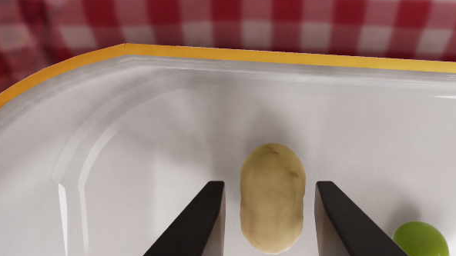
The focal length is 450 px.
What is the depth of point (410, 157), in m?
0.123
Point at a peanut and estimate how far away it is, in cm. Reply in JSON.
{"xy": [273, 221], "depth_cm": 10.9}
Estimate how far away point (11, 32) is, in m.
0.107
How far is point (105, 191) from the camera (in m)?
0.124
